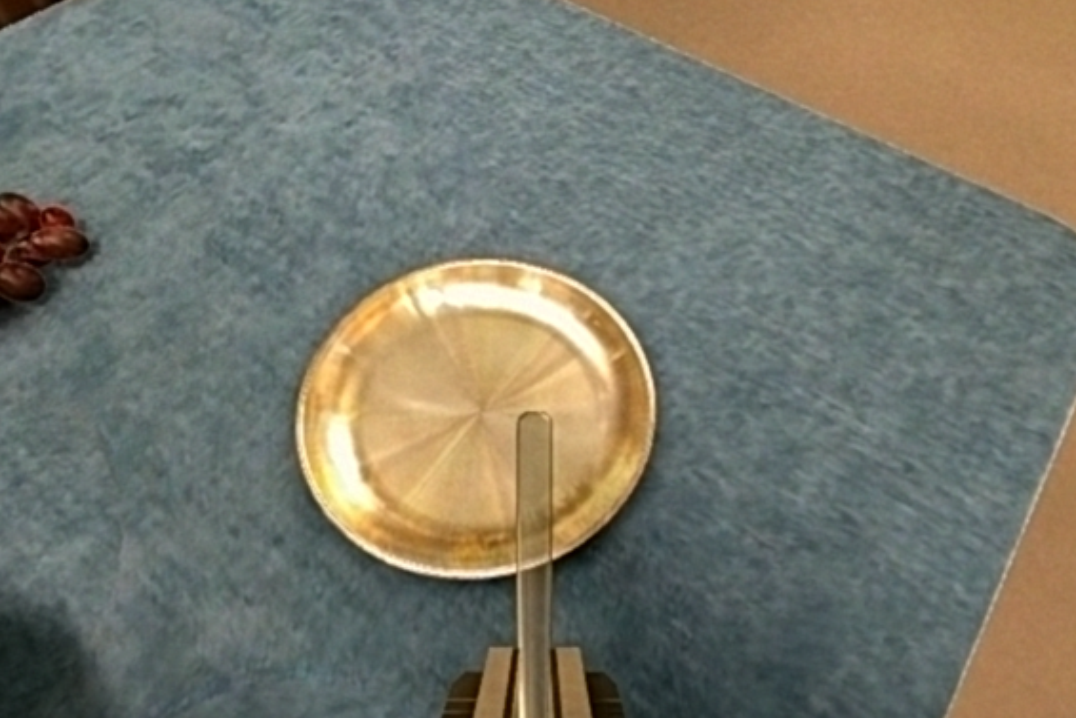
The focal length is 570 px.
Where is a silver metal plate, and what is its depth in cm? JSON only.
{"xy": [379, 444], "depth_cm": 22.8}
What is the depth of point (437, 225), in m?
0.28
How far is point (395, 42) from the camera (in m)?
0.35
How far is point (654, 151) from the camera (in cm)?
30.9
